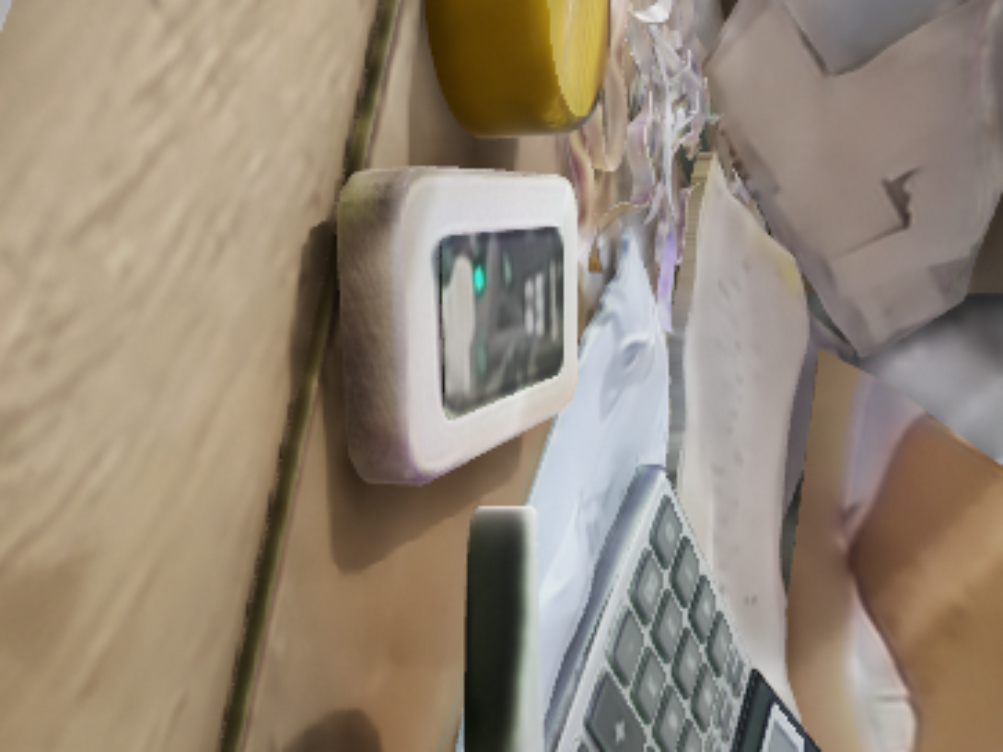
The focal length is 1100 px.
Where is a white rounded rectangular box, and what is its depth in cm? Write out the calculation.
Position in the image: (440, 393)
Endpoints: (457, 168), (457, 466)
Span in pixels = 466 − 168 = 298 px
Physical span ≈ 6.1 cm
Distance from the camera = focal length × physical span ÷ span in pixels = 1100 × 6.1 ÷ 298 = 22.5 cm
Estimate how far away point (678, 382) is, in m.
0.416
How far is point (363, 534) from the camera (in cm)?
22.7
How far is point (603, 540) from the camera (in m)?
0.351
